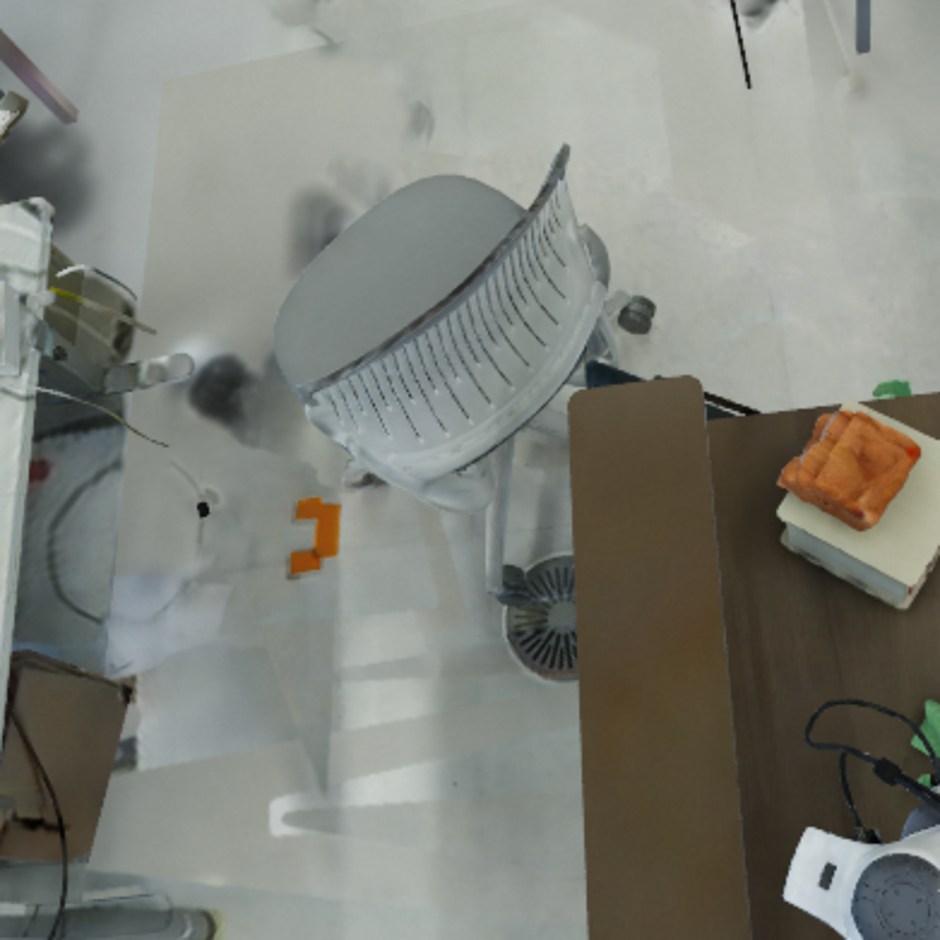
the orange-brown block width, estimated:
10.4 cm
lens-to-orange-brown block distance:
108.6 cm
